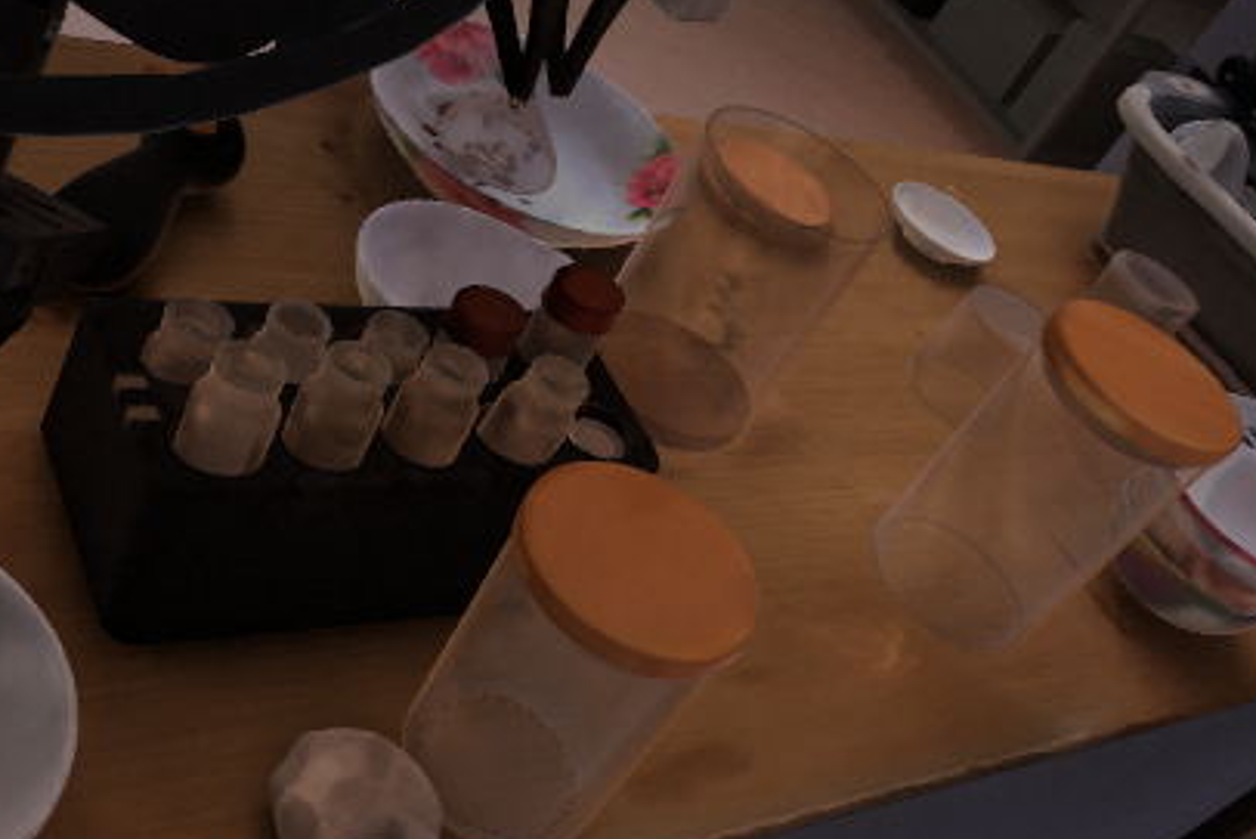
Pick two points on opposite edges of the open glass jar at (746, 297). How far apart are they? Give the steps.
Actual size ≈ 9.7 cm
Edges: (646, 225), (809, 342)
Apparent size = √((809 − 646)² + (342 − 225)²) = 201 px
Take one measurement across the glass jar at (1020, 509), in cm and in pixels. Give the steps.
Actual size ≈ 9.4 cm
Edges: (946, 444), (1094, 573)
Apparent size = √((1094 − 946)² + (573 − 444)²) = 196 px
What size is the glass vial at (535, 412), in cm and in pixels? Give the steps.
Actual size ≈ 4.3 cm
Edges: (504, 457), (571, 362)
Apparent size = √((571 − 504)² + (457 − 362)²) = 116 px
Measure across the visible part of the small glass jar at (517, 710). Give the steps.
Actual size ≈ 7.7 cm
Edges: (439, 657), (621, 780)
Apparent size = √((621 − 439)² + (780 − 657)²) = 220 px
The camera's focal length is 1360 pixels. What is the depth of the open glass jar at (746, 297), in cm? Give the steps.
Distance from the camera = focal length × actual size / apparent size = 1360 × 9.7 / 201 = 65.6 cm
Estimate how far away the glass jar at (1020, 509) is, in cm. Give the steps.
Distance from the camera = focal length × actual size / apparent size = 1360 × 9.4 / 196 = 65.2 cm
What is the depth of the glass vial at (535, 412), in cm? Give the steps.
Distance from the camera = focal length × actual size / apparent size = 1360 × 4.3 / 116 = 50.4 cm
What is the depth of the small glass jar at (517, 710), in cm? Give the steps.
Distance from the camera = focal length × actual size / apparent size = 1360 × 7.7 / 220 = 47.6 cm
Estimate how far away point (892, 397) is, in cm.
83.9
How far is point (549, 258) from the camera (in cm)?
70.2
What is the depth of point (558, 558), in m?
0.424
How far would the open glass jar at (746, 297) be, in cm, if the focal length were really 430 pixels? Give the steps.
Distance from the camera = focal length × actual size / apparent size = 430 × 9.7 / 201 = 20.8 cm
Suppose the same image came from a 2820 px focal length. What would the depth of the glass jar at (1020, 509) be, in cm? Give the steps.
Distance from the camera = focal length × actual size / apparent size = 2820 × 9.4 / 196 = 135.2 cm
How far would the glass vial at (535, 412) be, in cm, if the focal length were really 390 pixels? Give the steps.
Distance from the camera = focal length × actual size / apparent size = 390 × 4.3 / 116 = 14.5 cm
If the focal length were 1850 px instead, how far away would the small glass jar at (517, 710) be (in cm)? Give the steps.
Distance from the camera = focal length × actual size / apparent size = 1850 × 7.7 / 220 = 64.8 cm
